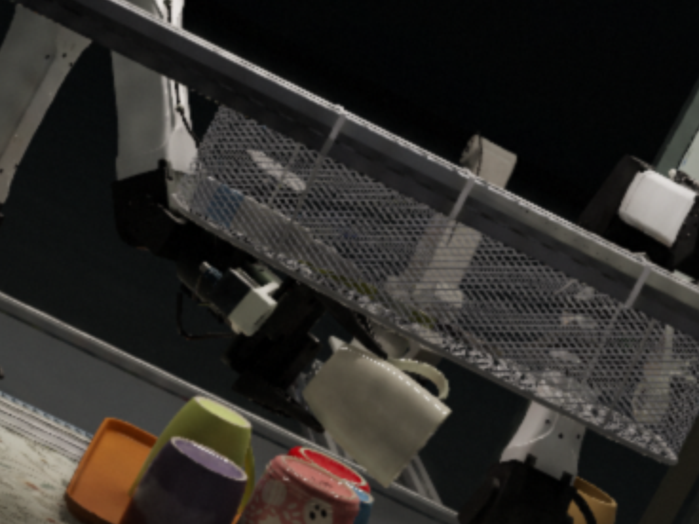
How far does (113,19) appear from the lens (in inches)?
88.02

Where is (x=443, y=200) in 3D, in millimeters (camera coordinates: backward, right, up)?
(-2276, 63, 42)

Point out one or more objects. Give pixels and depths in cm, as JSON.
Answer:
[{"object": "white mesh basket", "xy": [492, 376], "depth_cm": 233.5}, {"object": "white mug", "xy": [358, 411], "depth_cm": 272.5}, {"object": "purple mug", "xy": [196, 517], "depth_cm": 285.0}]

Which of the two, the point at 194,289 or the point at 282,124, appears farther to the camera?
the point at 194,289

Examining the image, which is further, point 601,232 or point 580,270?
point 601,232

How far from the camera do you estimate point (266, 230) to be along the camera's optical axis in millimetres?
2300

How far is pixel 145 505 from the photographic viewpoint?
2.860m

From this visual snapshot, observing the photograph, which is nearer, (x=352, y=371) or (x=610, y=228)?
(x=352, y=371)

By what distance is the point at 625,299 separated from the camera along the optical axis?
2.304 m

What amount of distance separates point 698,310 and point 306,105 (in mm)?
309

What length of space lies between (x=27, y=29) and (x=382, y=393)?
50.4 cm

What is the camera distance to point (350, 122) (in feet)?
7.406

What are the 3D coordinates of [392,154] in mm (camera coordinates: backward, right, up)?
(-2265, 29, 72)

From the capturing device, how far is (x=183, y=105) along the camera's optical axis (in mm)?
2904

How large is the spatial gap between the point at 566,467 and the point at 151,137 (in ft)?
1.768

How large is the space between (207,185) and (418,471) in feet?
5.012

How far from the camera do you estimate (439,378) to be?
2.806 metres

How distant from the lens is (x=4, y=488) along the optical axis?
9.318 feet
